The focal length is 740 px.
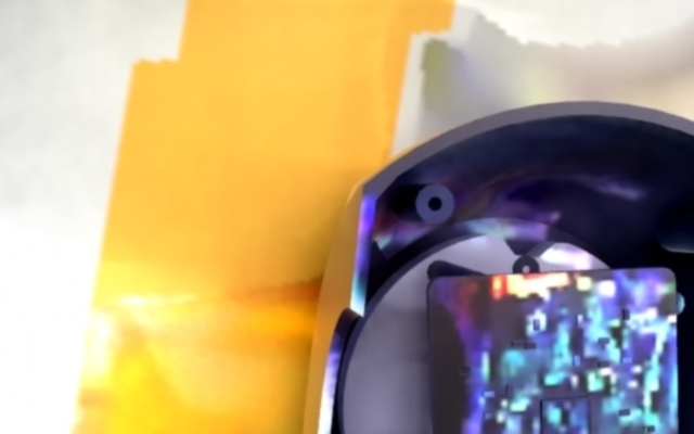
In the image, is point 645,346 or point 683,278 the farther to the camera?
point 683,278

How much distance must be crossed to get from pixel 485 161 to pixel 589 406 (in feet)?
0.141

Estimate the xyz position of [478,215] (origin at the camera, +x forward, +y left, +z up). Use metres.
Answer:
(0.143, -0.025, 0.000)

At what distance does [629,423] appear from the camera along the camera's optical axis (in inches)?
4.64

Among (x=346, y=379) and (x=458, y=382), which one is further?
(x=346, y=379)

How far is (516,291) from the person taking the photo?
11.4cm

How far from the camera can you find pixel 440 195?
11.3cm

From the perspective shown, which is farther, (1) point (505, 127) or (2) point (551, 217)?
(2) point (551, 217)

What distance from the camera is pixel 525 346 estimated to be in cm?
11.4

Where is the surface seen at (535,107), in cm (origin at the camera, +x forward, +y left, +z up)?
(10.7, -2.7, 1.6)

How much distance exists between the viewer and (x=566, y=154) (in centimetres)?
12.8

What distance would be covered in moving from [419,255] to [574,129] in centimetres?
3.8

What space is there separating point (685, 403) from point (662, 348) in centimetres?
3.4

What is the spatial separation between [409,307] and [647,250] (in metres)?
0.049

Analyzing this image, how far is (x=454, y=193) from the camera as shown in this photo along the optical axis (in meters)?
0.136

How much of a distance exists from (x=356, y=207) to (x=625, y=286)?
0.046m

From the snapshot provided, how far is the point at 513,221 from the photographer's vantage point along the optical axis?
145 millimetres

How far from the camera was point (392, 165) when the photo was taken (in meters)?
0.104

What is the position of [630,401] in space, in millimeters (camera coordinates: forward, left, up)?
(118, -45, -29)

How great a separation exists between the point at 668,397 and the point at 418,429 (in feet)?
0.141

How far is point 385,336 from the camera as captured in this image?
135mm
